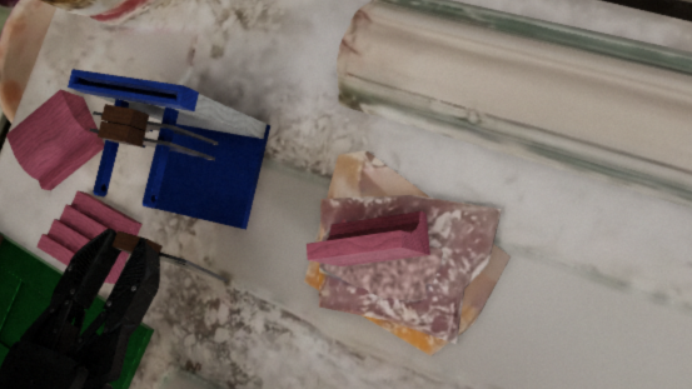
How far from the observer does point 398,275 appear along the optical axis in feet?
2.760

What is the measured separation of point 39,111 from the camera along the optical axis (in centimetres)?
101.7

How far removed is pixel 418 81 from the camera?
84.5 centimetres

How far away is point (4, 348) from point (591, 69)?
703 millimetres

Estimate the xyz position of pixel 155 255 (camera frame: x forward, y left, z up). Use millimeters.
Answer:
(796, 167, -54)

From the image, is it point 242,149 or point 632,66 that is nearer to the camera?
point 632,66

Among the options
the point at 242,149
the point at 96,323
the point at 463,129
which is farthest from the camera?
the point at 242,149

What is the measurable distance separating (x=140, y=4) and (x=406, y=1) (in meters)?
0.322

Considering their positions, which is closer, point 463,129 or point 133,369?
point 463,129

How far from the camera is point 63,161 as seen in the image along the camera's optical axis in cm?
102.2

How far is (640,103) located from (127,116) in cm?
44.5

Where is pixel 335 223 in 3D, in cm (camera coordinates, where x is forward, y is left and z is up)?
(87.6, 1.0, -2.8)

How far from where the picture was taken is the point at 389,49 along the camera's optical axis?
86.1 centimetres

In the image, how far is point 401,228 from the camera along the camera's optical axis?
0.818 m

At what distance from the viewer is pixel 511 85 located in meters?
0.805

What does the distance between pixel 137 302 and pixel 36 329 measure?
0.095 meters

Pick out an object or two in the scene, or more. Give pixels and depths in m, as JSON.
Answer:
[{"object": "ovolo moulding length", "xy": [44, 136], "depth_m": 1.010}, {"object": "pink curved block", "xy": [351, 250], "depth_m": 0.786}, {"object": "beige orange slab", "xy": [368, 170], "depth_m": 0.875}, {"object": "step knife", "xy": [180, 264], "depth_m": 0.825}, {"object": "mottled maroon slab", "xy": [412, 298], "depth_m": 0.833}, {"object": "ovolo knife", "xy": [145, 125], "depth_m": 0.829}]

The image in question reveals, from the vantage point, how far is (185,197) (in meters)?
0.952
